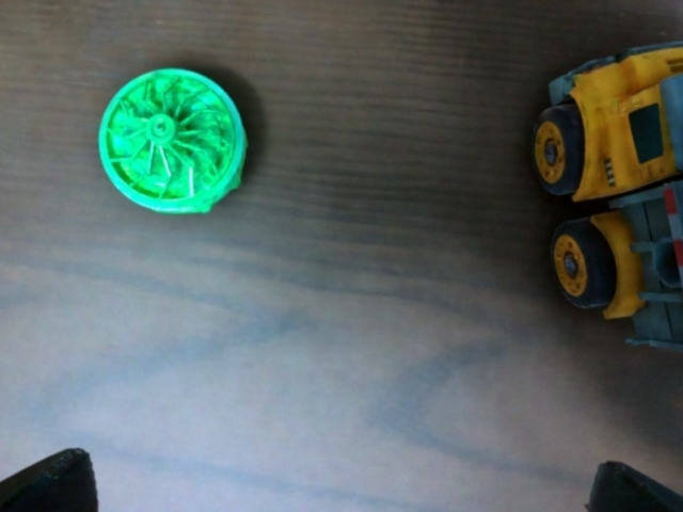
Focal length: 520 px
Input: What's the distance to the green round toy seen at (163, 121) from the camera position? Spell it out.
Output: Seventeen centimetres.
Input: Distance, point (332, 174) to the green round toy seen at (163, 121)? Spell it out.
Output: Seven centimetres.
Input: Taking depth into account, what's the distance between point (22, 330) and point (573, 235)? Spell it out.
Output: Twenty-one centimetres.
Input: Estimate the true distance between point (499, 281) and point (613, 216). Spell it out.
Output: Five centimetres.
